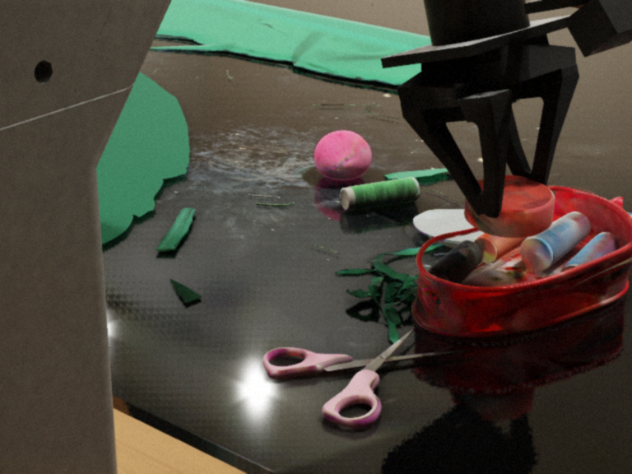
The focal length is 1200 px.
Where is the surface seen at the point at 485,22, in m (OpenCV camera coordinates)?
(0.093, -0.118, 0.658)

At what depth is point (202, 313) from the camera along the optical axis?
2.349ft

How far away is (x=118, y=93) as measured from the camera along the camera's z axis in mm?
440

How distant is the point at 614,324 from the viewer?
0.71m

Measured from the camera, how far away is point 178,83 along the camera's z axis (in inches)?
43.78

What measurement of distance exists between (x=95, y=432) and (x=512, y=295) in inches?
11.17

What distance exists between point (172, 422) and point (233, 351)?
7.5 cm

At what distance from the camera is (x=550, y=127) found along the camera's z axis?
700 mm

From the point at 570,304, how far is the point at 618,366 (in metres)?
0.06

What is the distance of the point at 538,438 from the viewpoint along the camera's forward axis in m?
0.60

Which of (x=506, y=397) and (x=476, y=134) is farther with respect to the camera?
(x=476, y=134)

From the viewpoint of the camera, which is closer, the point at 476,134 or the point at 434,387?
the point at 434,387

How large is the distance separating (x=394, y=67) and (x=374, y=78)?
1.34 inches

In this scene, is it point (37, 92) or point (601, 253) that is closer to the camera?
point (37, 92)

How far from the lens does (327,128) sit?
3.307 feet

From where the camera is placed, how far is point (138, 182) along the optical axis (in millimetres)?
880

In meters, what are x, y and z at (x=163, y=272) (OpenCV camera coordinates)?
(-0.096, 0.023, 0.763)
